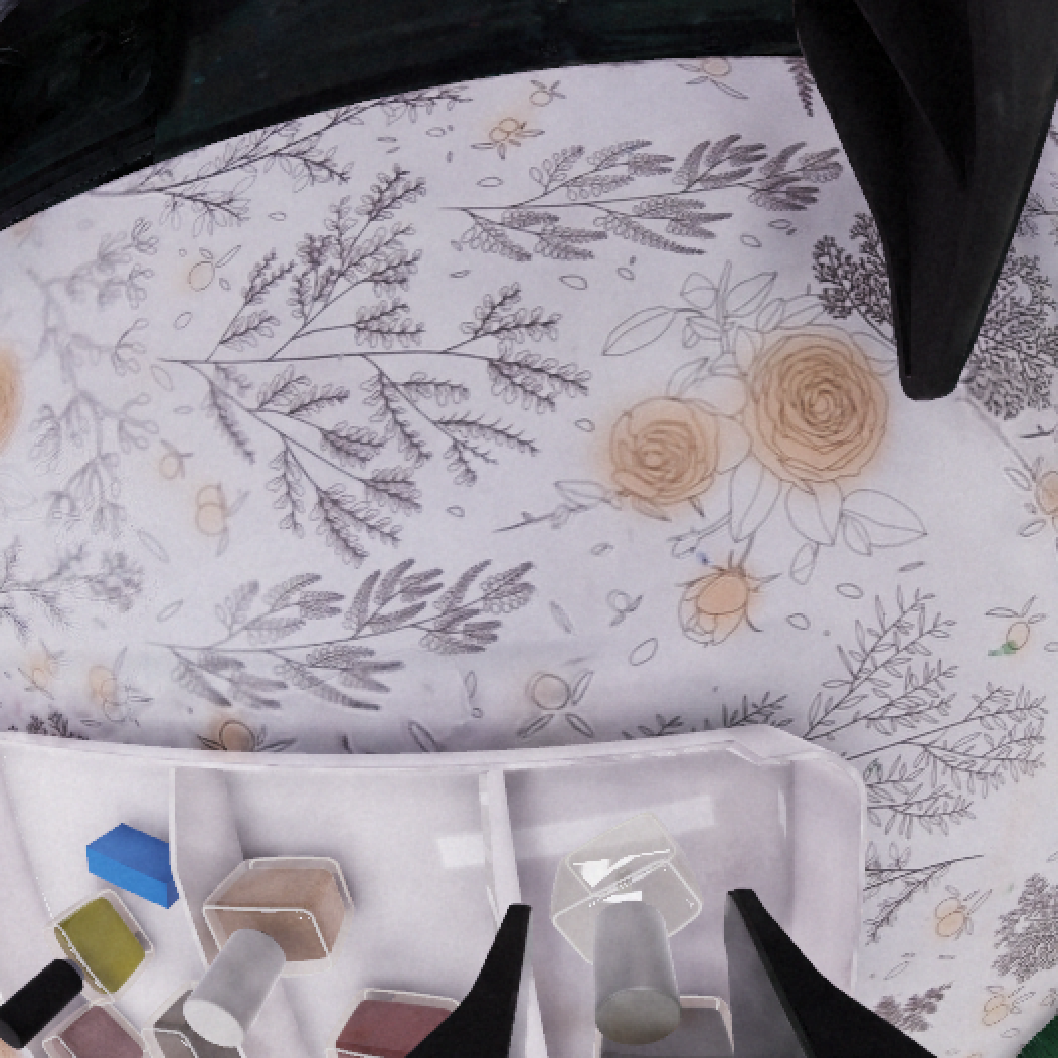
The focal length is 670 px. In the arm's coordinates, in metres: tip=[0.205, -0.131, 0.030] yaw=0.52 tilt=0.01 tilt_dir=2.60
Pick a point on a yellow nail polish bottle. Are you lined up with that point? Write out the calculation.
Yellow nail polish bottle: at (95, 940)
Where the gripper would land: (631, 946)
Gap right in the picture ≈ -0.156 m
Gap up in the picture ≈ -0.047 m
Picture right, in the arm's axes = (cos(yaw), sin(yaw)) = (cos(0.52), sin(0.52)) = (0.868, 0.497)
Picture up, in the arm's axes = (-sin(yaw), cos(yaw)) = (-0.497, 0.868)
Move = gap right * picture right + gap up * picture up = -0.156 * (0.868, 0.497) + (-0.047) * (-0.497, 0.868) = (-0.112, -0.118) m
Target = tip + move = (0.205, -0.131) + (-0.112, -0.118) = (0.093, -0.249) m
Distance to move = sqrt((-0.112)^2 + (-0.118)^2) = 0.163 m
Lined up (within 0.02 m)? 0.163 >= 0.02, so no
